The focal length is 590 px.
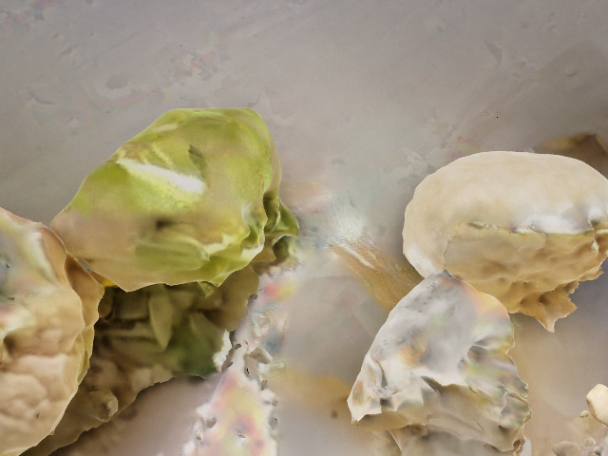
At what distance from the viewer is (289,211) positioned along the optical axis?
0.427 meters

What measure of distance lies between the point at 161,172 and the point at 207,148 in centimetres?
3.3

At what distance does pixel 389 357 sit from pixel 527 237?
0.348ft

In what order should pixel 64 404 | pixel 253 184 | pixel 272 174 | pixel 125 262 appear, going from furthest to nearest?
pixel 272 174, pixel 253 184, pixel 125 262, pixel 64 404

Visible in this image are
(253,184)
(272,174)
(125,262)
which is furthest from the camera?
(272,174)

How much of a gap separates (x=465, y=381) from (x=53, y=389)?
8.59 inches

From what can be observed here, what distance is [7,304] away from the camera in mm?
301

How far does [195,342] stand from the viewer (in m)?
0.400

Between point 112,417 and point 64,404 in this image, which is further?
point 112,417

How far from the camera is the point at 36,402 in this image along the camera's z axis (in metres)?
0.299

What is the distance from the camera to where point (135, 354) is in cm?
39.8

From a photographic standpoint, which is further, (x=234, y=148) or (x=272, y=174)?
(x=272, y=174)

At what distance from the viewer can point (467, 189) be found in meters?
0.357

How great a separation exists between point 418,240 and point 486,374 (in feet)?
0.336

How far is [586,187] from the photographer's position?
0.354 meters

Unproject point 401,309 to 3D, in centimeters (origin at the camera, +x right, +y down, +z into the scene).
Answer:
(5.7, 4.8, 34.9)

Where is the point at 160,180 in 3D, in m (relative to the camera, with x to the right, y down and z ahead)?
(-0.080, -0.027, 0.329)

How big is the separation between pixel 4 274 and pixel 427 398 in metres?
0.240

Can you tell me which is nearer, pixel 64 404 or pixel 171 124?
pixel 64 404

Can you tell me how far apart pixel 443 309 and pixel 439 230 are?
57 millimetres

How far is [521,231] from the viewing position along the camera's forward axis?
343mm

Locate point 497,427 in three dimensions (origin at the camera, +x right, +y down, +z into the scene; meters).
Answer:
(0.105, 0.108, 0.323)

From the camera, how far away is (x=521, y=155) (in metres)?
0.370
